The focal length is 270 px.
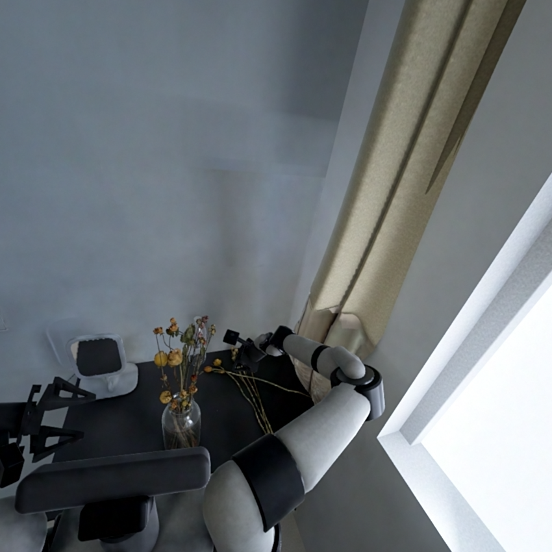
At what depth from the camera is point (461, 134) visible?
512mm

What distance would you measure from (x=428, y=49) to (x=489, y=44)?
91mm

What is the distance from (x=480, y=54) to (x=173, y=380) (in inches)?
45.06

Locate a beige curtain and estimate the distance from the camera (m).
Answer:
(439,43), 0.471 m

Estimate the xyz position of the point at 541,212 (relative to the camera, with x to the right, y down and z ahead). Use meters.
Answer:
(0.413, -0.097, 0.450)

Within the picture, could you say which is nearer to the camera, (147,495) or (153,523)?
(147,495)

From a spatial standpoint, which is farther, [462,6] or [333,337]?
[333,337]

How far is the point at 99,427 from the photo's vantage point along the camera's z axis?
2.599ft

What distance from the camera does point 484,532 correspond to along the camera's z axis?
599 millimetres

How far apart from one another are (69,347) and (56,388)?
0.335 meters

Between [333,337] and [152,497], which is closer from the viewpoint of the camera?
[152,497]

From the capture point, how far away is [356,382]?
458 mm

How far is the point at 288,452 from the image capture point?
335 millimetres

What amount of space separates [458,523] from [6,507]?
32.37 inches

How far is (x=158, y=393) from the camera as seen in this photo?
92.3 centimetres

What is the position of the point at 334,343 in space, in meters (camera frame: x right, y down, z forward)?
(0.159, 0.189, 0.761)

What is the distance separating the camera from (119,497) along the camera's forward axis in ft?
0.835

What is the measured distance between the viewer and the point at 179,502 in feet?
1.176

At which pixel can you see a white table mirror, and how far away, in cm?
[99,371], 83.0 cm
